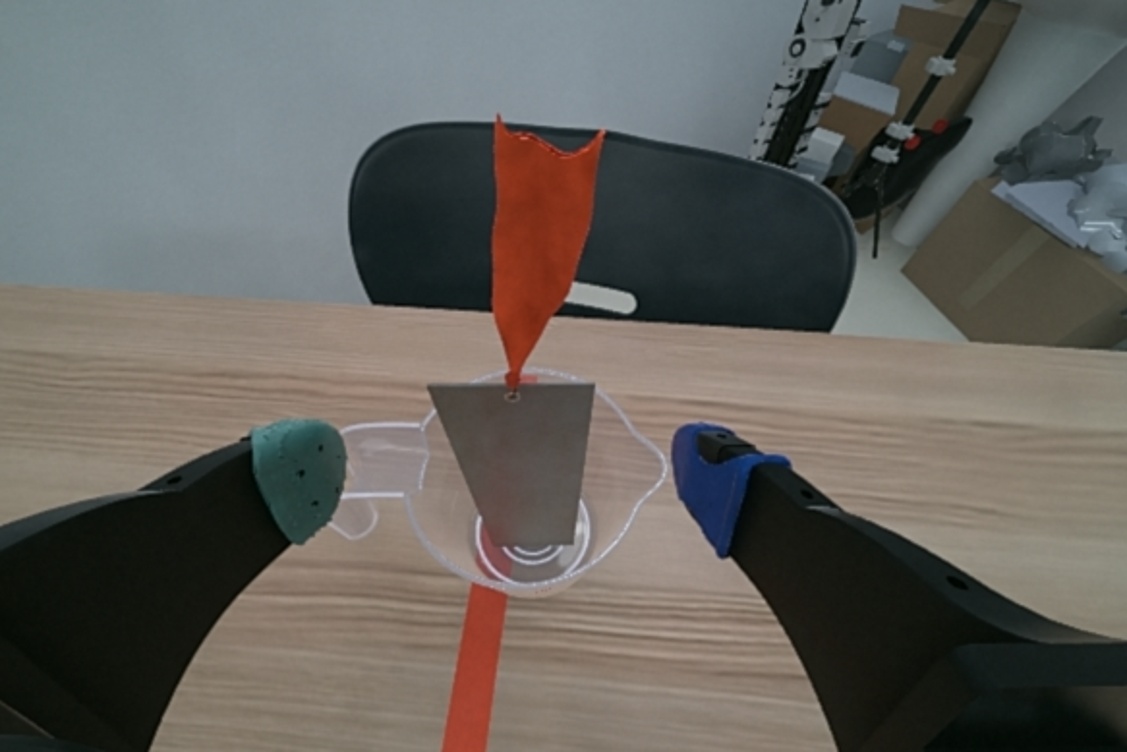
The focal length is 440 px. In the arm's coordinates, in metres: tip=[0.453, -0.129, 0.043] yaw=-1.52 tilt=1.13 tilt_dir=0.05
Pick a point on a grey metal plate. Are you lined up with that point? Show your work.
Grey metal plate: pixel (534, 495)
Spot straight below the gripper: (533, 557)
Gap right in the picture ~ 0.003 m
Gap up in the picture ~ 0.006 m
Picture right, in the arm's axes = (cos(yaw), sin(yaw)) = (cos(-1.52), sin(-1.52)) = (0.051, -0.999)
Picture up, in the arm's axes = (-sin(yaw), cos(yaw)) = (0.999, 0.051)
Move = gap right * picture right + gap up * picture up = 0.003 * (0.051, -0.999) + 0.006 * (0.999, 0.051) = (0.006, -0.003) m
Target = tip + move = (0.453, -0.129) + (0.006, -0.003) = (0.459, -0.132) m
Distance to move = sqrt(0.006**2 + (-0.003)**2) = 0.007 m
Lined up (within 0.02 m)? 0.007 < 0.02, so yes
